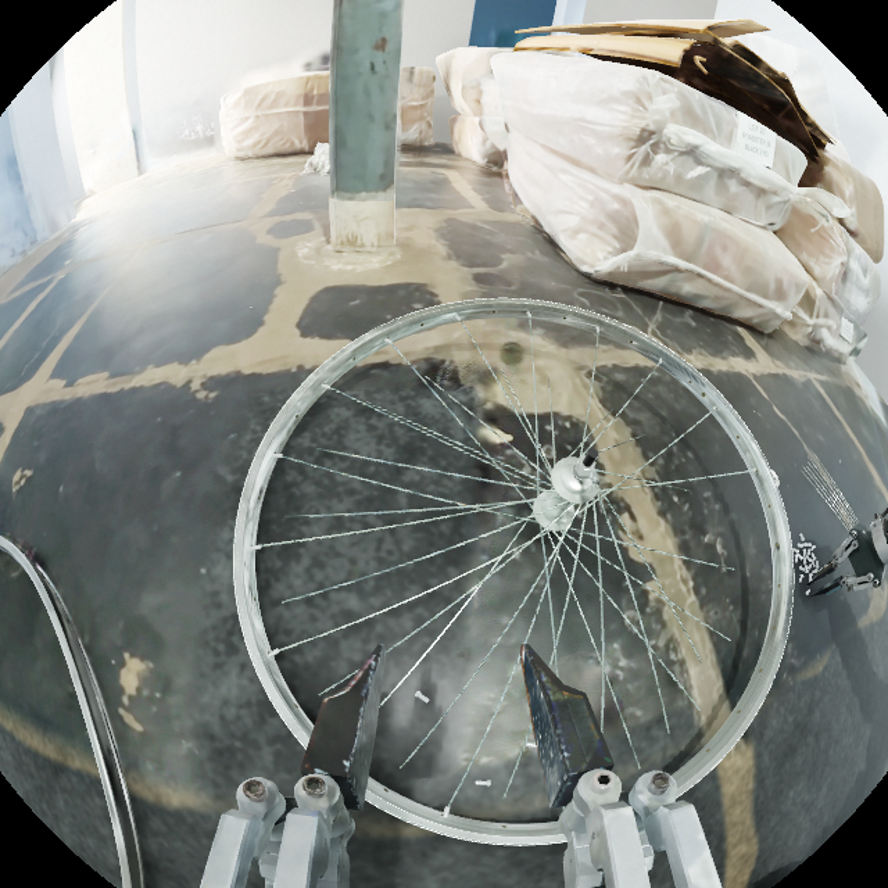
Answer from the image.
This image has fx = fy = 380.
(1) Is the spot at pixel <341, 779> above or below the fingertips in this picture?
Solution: Below
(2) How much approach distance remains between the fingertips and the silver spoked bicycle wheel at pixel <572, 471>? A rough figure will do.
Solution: 7 inches
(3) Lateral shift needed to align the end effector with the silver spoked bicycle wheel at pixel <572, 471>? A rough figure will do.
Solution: 4 inches to the right
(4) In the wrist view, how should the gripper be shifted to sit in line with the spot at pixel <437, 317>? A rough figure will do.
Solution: 0 inches to the left / 7 inches up
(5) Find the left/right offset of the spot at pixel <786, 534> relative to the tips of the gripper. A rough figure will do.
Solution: 15 inches to the right
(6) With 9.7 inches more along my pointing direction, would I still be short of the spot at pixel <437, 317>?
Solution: Yes
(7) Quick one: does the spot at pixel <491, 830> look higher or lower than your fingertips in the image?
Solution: Lower
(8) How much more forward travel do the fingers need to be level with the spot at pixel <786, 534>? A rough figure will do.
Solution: 7 inches
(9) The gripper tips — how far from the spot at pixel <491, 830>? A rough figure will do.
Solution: 9 inches
